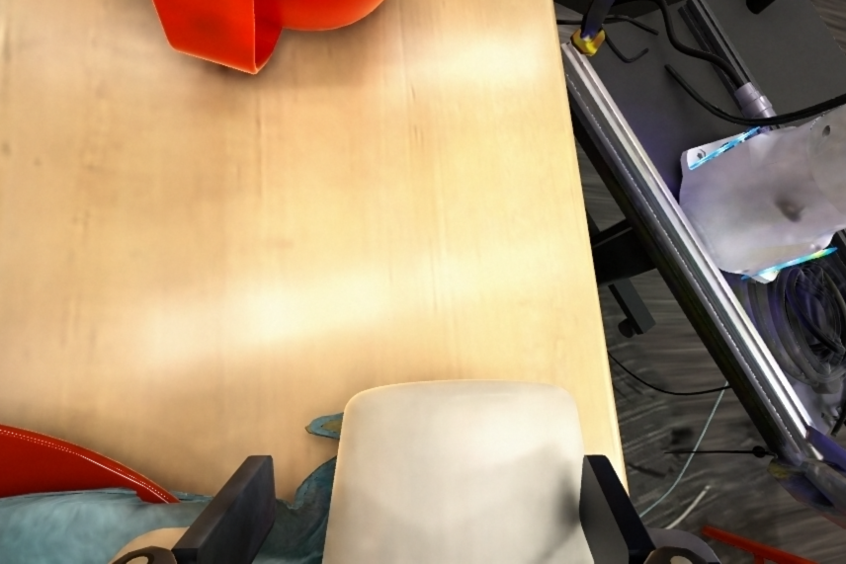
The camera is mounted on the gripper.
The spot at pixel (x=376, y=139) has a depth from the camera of 23.2 cm.
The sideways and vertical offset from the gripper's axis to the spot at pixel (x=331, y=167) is 5.1 cm left and 9.2 cm up.
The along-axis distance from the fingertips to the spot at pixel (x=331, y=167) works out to 9.2 cm.
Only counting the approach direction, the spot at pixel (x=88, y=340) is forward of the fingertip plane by 3.0 cm.
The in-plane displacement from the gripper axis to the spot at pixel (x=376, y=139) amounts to 3.3 cm left and 10.6 cm up.
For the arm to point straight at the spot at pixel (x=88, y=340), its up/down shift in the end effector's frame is 2.8 cm up.
